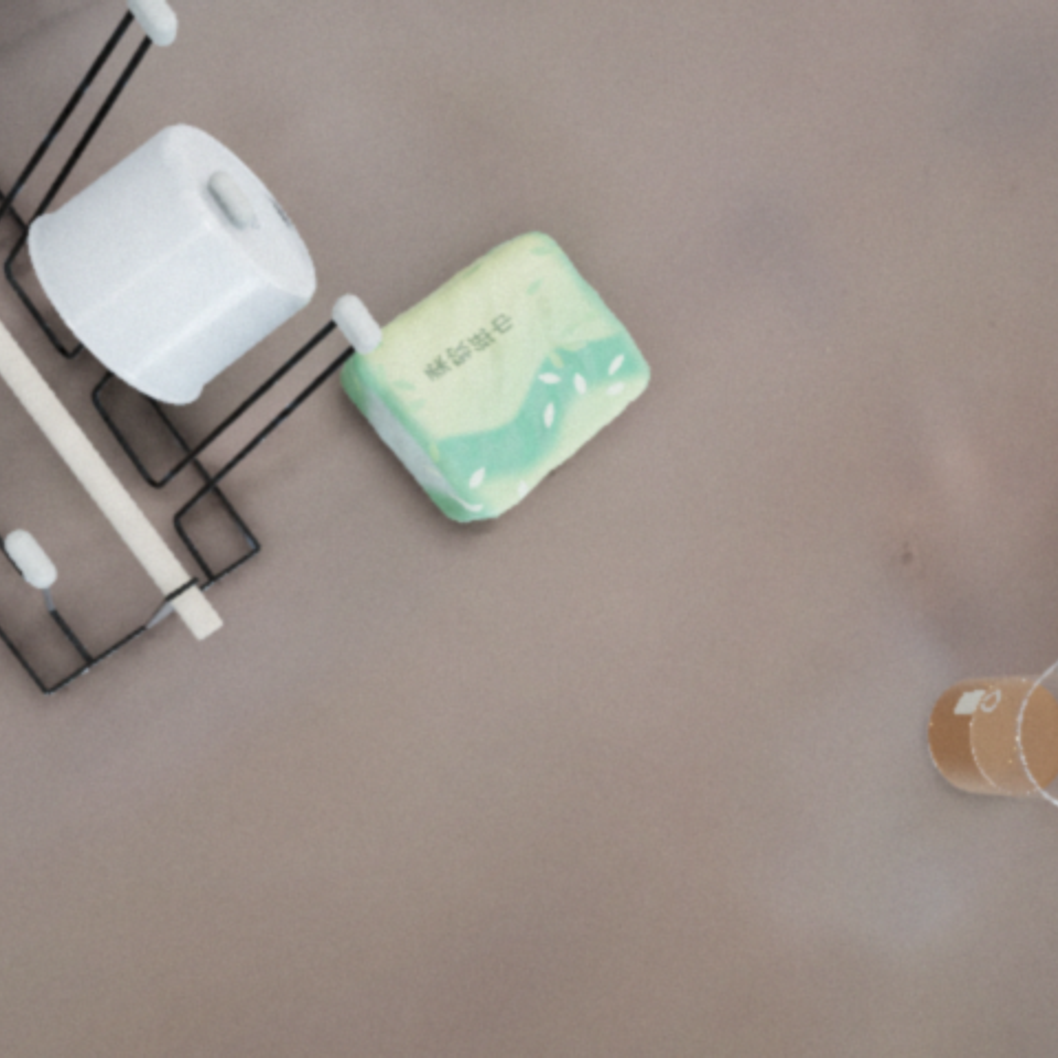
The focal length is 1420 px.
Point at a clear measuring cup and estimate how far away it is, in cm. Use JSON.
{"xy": [997, 739], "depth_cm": 78.2}
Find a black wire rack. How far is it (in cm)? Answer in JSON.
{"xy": [98, 483], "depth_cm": 52.9}
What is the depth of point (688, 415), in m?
0.821
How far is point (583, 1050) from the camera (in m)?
0.752
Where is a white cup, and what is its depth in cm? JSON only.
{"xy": [137, 256], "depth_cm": 55.0}
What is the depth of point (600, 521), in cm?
79.3
